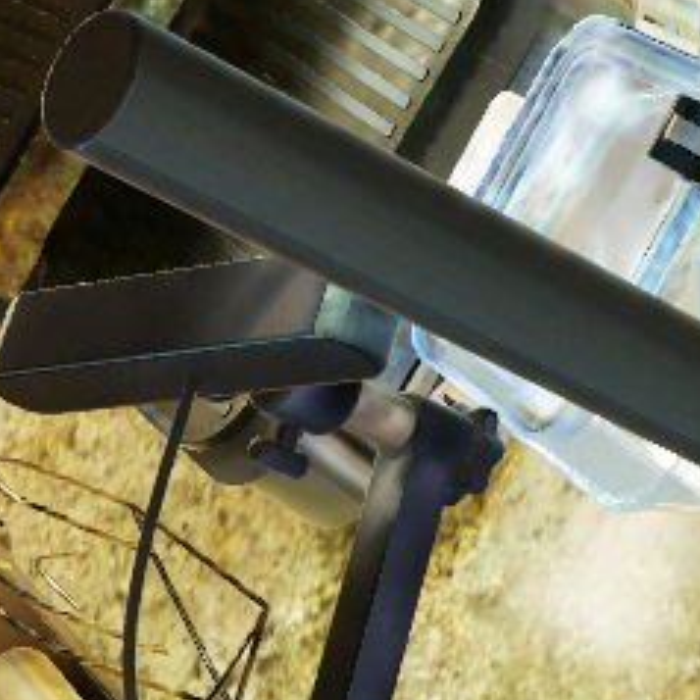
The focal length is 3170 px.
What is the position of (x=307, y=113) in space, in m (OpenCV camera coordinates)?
(-0.009, -0.049, 0.651)

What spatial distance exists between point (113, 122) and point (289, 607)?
955mm

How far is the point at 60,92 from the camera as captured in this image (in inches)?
24.94

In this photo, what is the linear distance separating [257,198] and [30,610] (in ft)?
3.49

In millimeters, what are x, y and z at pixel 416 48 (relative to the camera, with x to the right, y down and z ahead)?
(31, -142, 1490)

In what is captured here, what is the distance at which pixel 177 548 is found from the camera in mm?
1641

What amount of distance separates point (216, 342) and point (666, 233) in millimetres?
317

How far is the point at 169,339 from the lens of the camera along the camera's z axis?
3.270 feet

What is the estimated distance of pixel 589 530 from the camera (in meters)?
1.42

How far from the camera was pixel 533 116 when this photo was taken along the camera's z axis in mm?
1386

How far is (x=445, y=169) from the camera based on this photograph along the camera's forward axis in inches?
57.65

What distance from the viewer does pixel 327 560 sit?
1.55m

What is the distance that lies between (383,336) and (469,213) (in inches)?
11.10

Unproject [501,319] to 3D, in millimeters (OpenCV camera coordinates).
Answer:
(33, -7, 684)

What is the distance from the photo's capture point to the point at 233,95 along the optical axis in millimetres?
634

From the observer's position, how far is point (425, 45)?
4.867 ft
